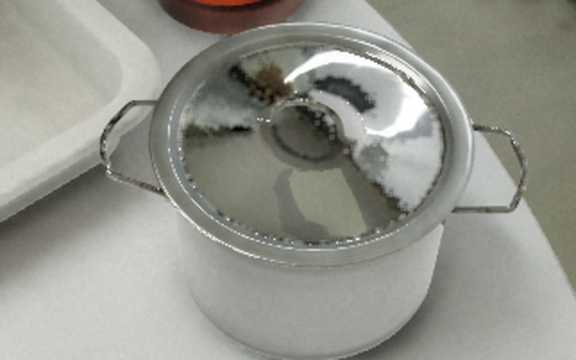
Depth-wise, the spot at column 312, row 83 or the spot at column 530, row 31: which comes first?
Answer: spot at column 312, row 83
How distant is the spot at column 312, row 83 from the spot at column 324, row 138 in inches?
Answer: 1.0
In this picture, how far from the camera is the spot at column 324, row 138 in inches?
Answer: 13.0
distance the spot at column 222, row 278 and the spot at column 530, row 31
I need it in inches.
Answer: 48.0
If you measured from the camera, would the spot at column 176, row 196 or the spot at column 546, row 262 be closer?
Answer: spot at column 176, row 196
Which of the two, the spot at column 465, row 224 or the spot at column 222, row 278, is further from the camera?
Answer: spot at column 465, row 224
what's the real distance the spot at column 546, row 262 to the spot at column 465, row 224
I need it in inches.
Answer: 1.2
